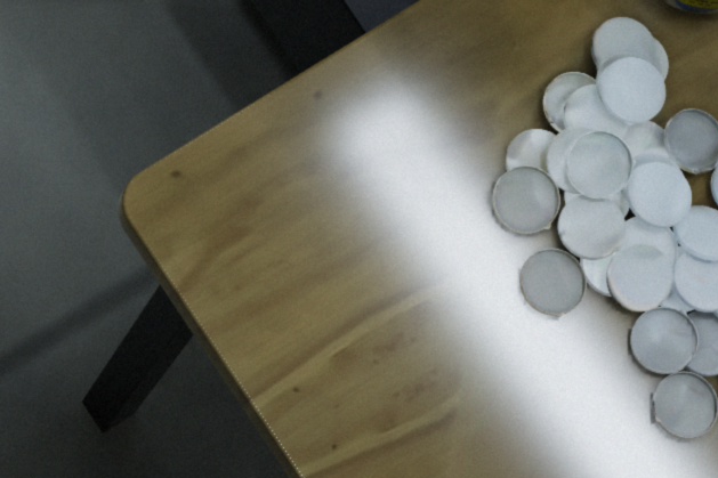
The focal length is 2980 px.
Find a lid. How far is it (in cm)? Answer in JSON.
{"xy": [661, 327], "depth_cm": 239.7}
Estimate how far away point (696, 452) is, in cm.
238.6
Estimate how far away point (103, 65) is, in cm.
312.9
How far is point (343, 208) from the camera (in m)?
2.358
